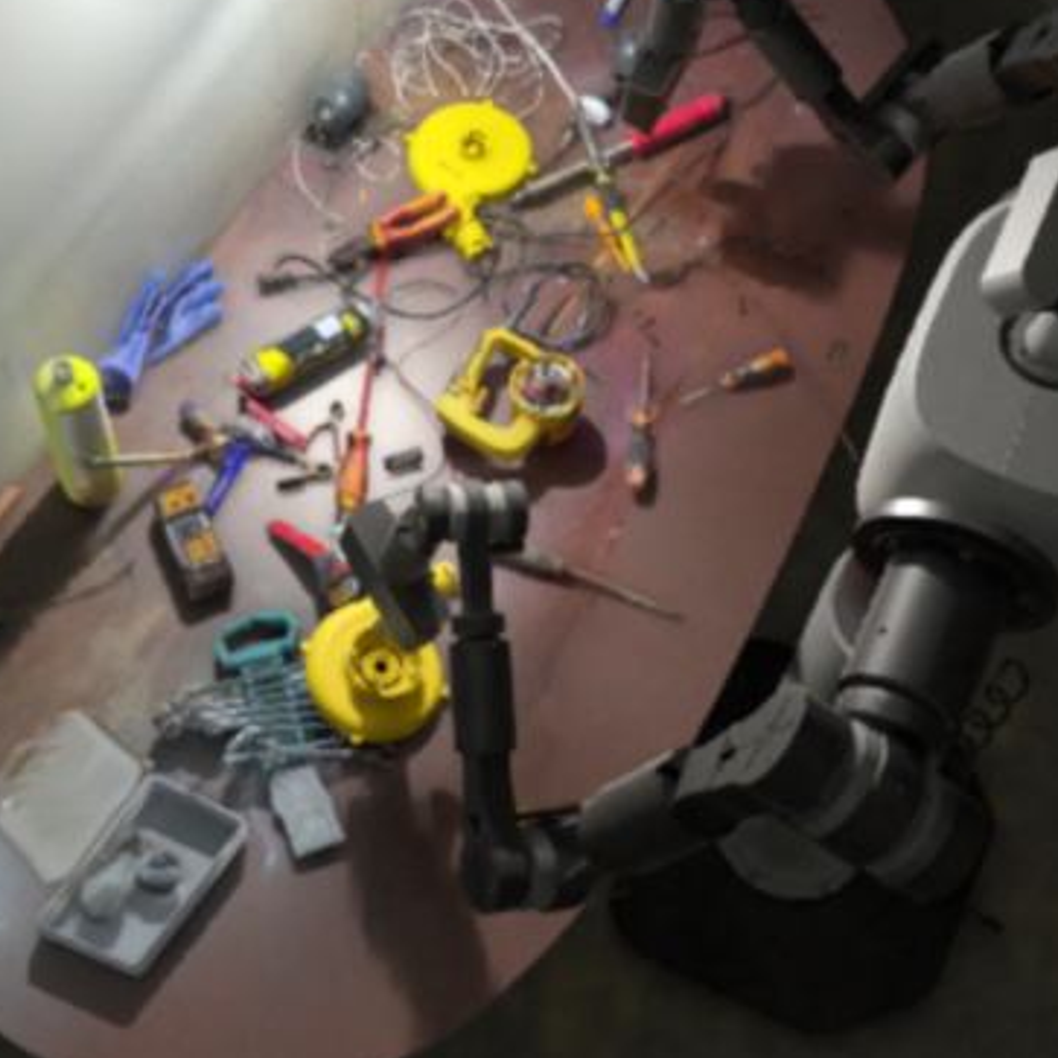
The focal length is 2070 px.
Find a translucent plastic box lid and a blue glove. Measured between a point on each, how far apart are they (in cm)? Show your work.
Translucent plastic box lid: at (62, 817), depth ≈ 224.2 cm
Blue glove: at (147, 304), depth ≈ 251.1 cm
Gap in the image plane ≈ 56.9 cm
Depth gap = 251.1 − 224.2 = 26.9 cm
Distance = √(gap in the image plane² + depth gap²) = √(56.9² + 26.9²) = 62.9 cm
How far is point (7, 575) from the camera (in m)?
2.409
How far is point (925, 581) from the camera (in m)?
1.702
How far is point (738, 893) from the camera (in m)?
2.886
